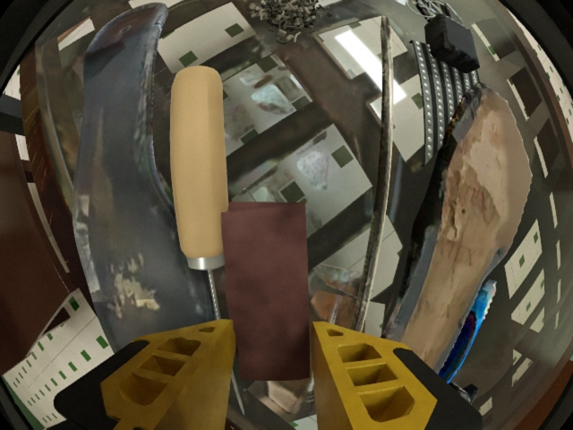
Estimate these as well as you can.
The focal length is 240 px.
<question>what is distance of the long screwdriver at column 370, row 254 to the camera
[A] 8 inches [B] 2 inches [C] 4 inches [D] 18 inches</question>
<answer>C</answer>
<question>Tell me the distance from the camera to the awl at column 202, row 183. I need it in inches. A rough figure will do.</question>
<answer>3 inches.</answer>
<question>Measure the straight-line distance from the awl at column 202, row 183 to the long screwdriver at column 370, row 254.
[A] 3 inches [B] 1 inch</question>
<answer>A</answer>
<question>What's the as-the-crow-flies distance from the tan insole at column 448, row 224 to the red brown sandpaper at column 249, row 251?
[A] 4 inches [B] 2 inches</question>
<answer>A</answer>
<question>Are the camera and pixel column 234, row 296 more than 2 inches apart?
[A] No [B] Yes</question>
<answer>B</answer>
